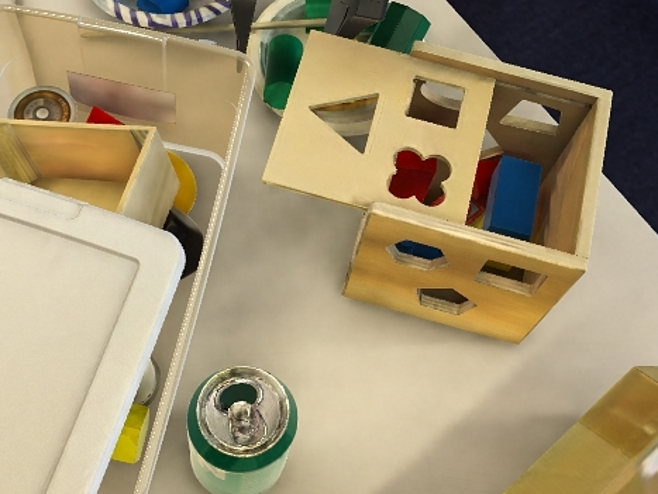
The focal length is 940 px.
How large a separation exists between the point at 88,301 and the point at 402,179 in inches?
10.02

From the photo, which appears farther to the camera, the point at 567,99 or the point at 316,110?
the point at 316,110

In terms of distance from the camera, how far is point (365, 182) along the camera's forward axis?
597mm

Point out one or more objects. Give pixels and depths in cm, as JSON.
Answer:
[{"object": "blue block", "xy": [510, 194], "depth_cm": 67.0}, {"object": "green soda can", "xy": [259, 407], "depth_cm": 54.2}, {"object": "wooden shape sorter box", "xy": [344, 71], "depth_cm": 63.1}]

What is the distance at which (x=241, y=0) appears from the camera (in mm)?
640

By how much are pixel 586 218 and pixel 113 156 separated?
12.74 inches

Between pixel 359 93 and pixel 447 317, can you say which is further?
pixel 447 317

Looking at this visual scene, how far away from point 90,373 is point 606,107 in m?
0.373

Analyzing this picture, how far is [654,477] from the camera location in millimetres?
562

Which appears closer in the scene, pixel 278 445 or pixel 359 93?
pixel 278 445

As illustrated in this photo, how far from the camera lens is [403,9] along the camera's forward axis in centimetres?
75.6

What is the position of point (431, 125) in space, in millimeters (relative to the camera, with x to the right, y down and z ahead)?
(68, -80, 620)

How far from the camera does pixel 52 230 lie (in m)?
0.560

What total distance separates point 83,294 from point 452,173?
244 millimetres

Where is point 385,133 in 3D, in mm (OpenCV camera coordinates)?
(37, -75, 614)

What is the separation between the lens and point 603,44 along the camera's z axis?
178.8 cm

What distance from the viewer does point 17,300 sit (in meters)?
0.545

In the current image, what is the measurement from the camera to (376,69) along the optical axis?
24.96 inches
